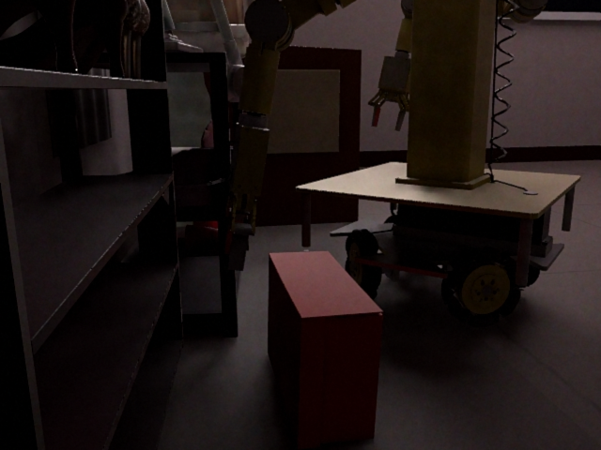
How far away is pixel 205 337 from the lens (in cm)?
113.7

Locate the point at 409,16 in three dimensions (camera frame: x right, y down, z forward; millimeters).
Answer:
(309, -590, 1568)

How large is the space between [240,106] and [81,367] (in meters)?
0.399

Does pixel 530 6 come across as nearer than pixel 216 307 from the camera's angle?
No

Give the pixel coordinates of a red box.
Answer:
(326, 402)

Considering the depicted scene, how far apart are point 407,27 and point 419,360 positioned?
990 millimetres

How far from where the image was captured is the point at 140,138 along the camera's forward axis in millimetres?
986

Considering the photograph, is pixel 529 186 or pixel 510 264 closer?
pixel 510 264

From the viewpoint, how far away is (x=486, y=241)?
3.974 ft

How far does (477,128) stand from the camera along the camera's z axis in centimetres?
119.5

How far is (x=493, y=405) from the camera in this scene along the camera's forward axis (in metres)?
0.885

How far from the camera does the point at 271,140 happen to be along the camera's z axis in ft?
6.481

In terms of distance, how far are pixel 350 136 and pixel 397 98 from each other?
1.382 feet

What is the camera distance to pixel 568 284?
142.6cm

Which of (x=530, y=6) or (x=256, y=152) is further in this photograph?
(x=530, y=6)

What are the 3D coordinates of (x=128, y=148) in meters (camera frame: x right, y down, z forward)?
(-0.562, -0.250, 1.812)

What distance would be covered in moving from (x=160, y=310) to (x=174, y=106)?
1266 mm

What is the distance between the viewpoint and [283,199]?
2036 mm
